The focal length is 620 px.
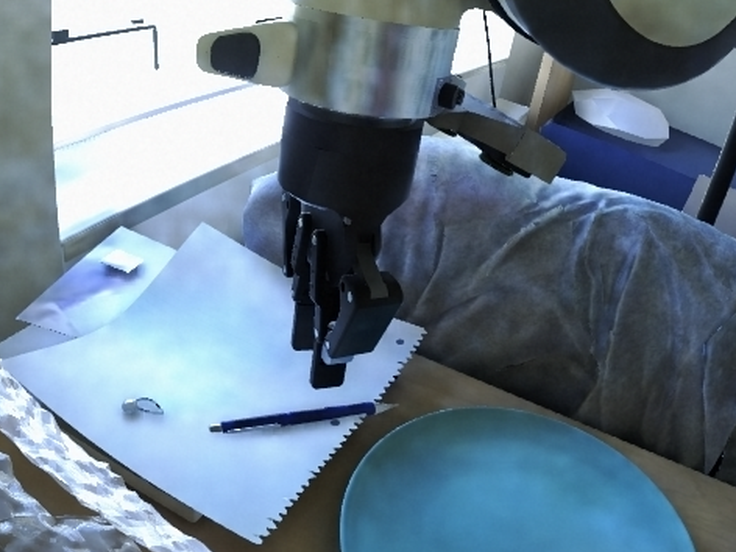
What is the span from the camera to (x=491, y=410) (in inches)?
19.13

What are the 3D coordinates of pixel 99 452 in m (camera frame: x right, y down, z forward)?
(-0.183, 0.117, 0.383)

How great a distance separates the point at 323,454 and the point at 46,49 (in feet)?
1.41

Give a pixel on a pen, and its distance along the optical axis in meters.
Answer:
(331,414), 0.445 meters

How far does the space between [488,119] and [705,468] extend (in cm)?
38.7

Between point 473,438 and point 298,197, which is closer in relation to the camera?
point 298,197

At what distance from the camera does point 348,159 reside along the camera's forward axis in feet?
0.99

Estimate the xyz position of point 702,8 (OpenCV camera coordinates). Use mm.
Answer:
(112, -93, 178)

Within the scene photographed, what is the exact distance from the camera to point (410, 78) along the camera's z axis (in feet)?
0.91

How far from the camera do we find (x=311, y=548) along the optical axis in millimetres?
370

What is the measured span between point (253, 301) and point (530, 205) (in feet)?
0.87

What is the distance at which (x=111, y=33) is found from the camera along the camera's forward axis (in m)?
0.82

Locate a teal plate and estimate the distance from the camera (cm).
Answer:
[552,537], 39.9 cm

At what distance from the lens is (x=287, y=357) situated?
499 mm

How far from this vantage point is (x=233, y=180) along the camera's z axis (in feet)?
2.86

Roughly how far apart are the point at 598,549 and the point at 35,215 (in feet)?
1.90

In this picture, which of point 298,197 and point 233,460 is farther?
point 233,460

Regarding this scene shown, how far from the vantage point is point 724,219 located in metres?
1.23

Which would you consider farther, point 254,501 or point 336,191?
point 254,501
